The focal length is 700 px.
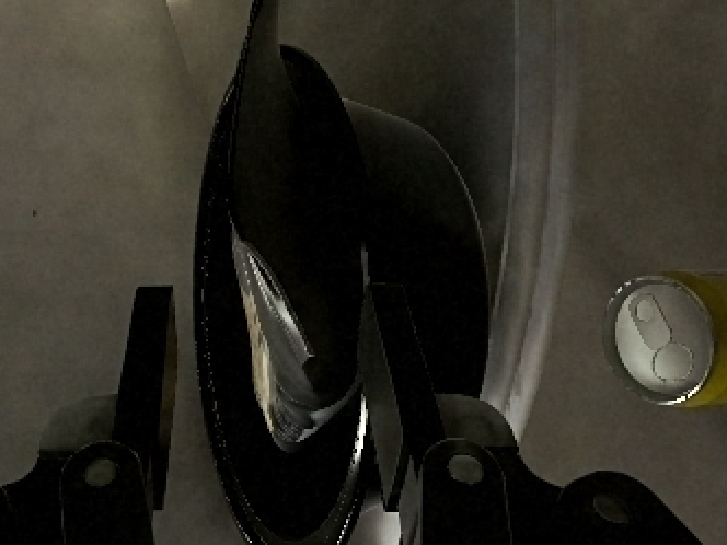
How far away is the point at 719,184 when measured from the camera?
1.527 feet

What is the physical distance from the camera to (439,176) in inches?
8.48

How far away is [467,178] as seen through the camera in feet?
0.755

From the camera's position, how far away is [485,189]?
8.78 inches

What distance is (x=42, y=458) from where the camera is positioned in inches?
3.99

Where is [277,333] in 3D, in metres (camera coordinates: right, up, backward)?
(-0.021, -0.012, -0.143)

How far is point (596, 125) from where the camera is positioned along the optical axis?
54.3cm

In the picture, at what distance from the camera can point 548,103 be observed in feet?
0.686

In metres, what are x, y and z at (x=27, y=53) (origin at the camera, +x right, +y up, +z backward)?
(-0.265, 0.170, -0.488)

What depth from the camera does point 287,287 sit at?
0.494 feet

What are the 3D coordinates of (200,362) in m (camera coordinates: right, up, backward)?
(-0.082, -0.041, -0.318)

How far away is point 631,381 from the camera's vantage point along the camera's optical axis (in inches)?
13.31
